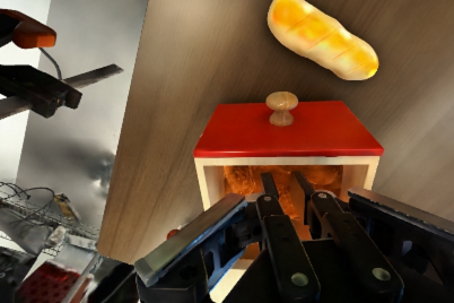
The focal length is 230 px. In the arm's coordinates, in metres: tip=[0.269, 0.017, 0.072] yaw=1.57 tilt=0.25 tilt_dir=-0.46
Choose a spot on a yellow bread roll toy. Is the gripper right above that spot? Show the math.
Yellow bread roll toy: at (302, 32)
Where the gripper would land: (279, 172)
Error right in the image ≈ 0.014 m
Error up in the image ≈ 0.095 m
Image right, in the arm's axes = (cos(yaw), sin(yaw)) = (cos(1.57), sin(1.57)) = (0.001, 1.000)
Image up, in the arm's axes = (-sin(yaw), cos(yaw)) = (-1.000, 0.001)
Move = error right × image right + error up × image up = 0.014 × (0.001, 1.000) + 0.095 × (-1.000, 0.001) = (-0.095, 0.014) m
Goal = tip + move = (0.269, 0.017) + (-0.095, 0.014) = (0.174, 0.031) m
Distance to move = √((-0.095)² + 0.014²) = 0.096 m
Lined up (within 0.02 m)? 0.096 ≥ 0.02, so no
